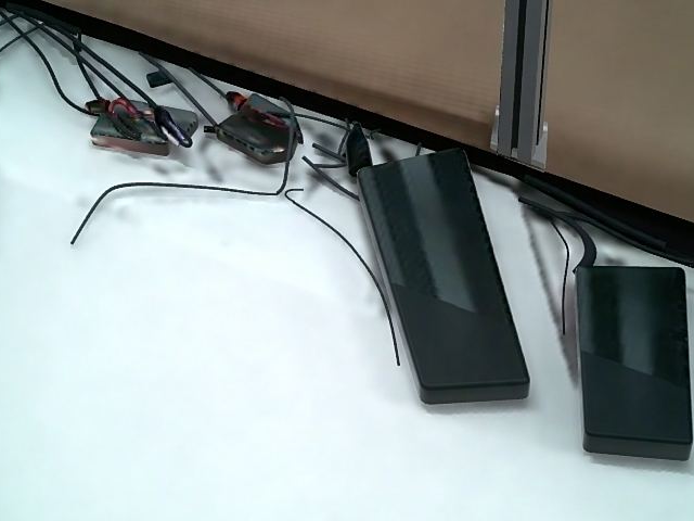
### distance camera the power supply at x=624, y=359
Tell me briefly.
Estimated at 10.5 feet.

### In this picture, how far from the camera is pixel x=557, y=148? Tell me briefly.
11.0 feet.

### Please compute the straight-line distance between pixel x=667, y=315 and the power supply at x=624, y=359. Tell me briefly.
About 0.2 feet apart.

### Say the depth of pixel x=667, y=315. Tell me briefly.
The depth is 10.6 feet.

